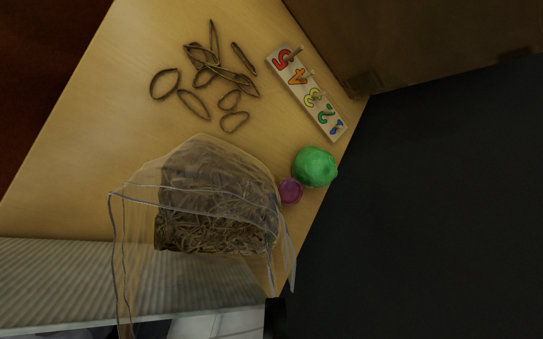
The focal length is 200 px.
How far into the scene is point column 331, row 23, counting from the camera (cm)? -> roughly 31.9cm
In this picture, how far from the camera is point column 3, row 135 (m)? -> roughly 0.360m
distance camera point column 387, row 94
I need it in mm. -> roughly 470mm
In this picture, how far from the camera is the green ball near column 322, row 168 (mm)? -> roughly 343mm
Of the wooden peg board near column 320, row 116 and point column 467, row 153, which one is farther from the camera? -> the wooden peg board near column 320, row 116
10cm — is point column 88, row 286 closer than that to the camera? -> no
